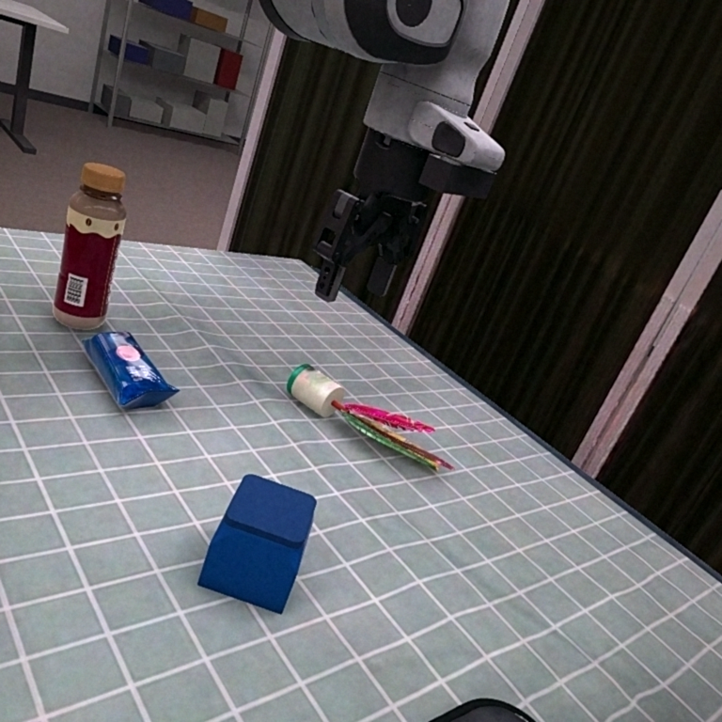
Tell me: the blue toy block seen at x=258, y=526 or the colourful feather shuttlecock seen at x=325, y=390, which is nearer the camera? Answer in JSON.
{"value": "blue toy block"}
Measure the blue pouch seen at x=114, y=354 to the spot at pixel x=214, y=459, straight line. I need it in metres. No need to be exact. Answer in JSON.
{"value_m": 0.15}
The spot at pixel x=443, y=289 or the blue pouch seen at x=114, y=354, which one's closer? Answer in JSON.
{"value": "blue pouch seen at x=114, y=354"}
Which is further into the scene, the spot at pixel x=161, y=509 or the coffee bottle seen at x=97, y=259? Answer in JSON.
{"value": "coffee bottle seen at x=97, y=259"}
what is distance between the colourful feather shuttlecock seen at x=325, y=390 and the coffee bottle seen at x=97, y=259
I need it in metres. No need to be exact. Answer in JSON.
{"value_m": 0.27}
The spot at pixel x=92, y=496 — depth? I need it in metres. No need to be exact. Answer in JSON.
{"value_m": 0.50}
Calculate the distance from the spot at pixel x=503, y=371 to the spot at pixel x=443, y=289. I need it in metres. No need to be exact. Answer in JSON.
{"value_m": 0.21}
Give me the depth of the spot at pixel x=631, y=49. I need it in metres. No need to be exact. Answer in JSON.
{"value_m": 1.07}
